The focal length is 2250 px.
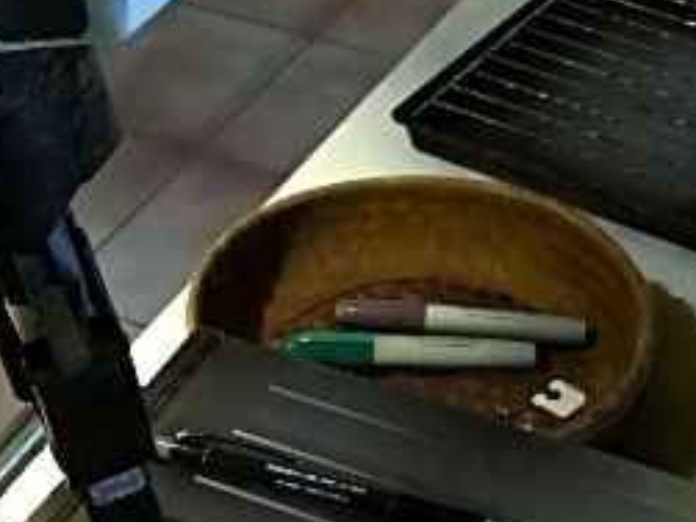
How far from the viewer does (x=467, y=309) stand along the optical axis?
4.086 ft

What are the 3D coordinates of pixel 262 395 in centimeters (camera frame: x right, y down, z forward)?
(-3.2, 5.0, 82.7)

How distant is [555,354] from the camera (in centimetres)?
124.7

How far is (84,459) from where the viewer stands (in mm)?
620

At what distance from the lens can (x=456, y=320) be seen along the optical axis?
124.2 cm

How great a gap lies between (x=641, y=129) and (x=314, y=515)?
67.4cm

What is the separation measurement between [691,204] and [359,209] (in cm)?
21.8

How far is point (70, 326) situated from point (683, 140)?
0.888 m

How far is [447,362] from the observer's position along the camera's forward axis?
1.226 m

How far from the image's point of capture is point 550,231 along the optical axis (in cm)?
127.4

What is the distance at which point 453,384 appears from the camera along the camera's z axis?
1.229 metres

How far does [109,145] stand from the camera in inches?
24.35

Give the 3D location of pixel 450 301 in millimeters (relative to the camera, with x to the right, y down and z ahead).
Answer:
(58, 23, 1285)

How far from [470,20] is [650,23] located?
4.84 inches
